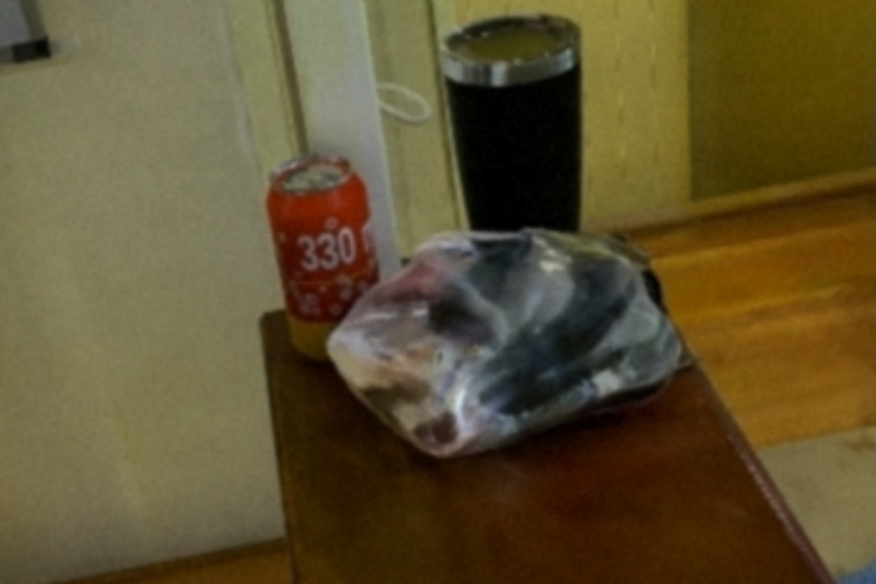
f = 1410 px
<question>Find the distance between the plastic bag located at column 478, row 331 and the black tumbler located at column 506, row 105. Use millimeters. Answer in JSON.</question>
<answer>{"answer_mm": 163}</answer>
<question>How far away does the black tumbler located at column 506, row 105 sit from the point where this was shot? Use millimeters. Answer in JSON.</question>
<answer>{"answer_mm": 870}</answer>
